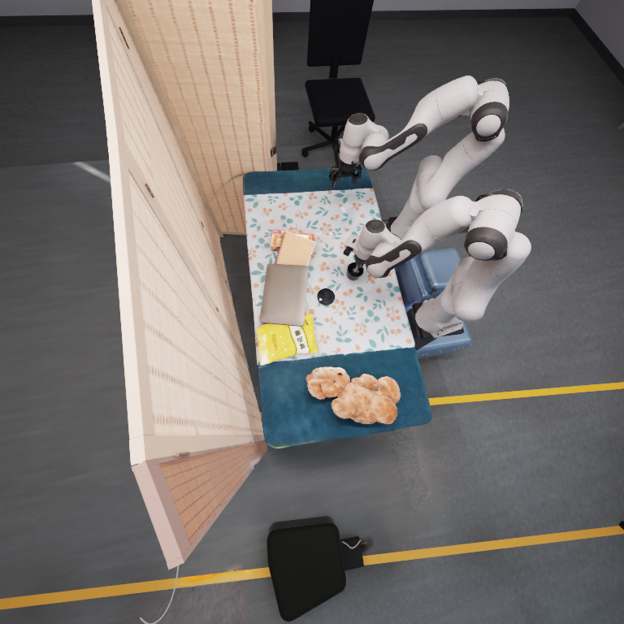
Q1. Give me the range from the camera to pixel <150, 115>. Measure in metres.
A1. 0.86 m

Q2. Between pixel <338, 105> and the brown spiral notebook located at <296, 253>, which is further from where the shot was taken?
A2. pixel <338, 105>

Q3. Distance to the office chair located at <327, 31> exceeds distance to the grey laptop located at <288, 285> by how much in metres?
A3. 0.76 m

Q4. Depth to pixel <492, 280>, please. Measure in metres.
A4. 0.96 m

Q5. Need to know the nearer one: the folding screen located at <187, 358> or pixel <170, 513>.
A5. pixel <170, 513>

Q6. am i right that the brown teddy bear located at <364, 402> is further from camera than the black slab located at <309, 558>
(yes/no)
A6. no

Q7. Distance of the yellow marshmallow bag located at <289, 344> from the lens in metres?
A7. 1.33 m

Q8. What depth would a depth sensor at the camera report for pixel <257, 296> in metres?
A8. 1.44 m

